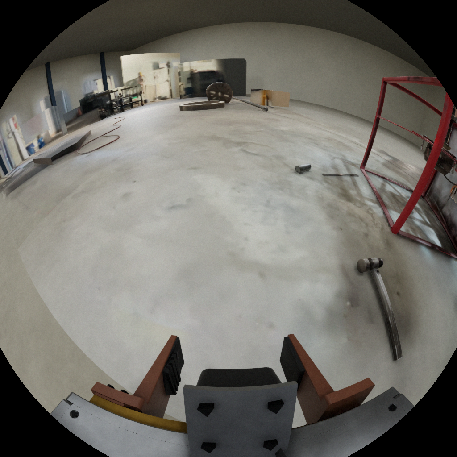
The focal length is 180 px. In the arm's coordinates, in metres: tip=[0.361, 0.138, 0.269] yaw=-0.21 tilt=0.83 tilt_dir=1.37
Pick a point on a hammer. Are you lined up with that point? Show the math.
Hammer: at (384, 296)
Going straight down, the gripper lands at: (230, 360)
Gap right in the picture ≈ 0.366 m
Gap up in the picture ≈ 0.075 m
Picture right, in the arm's axes = (cos(yaw), sin(yaw)) = (cos(-0.21), sin(-0.21)) = (0.978, -0.208)
Picture up, in the arm's axes = (-sin(yaw), cos(yaw)) = (0.208, 0.978)
Move = gap right · picture right + gap up · picture up = 0.366 · (0.978, -0.208) + 0.075 · (0.208, 0.978) = (0.374, -0.003) m
New position = tip + move = (0.361, 0.138) + (0.374, -0.003) = (0.735, 0.135) m
Distance to move = √(0.374² + (-0.003)²) = 0.374 m
Lined up (within 0.02 m)? 0.374 ≥ 0.02, so no
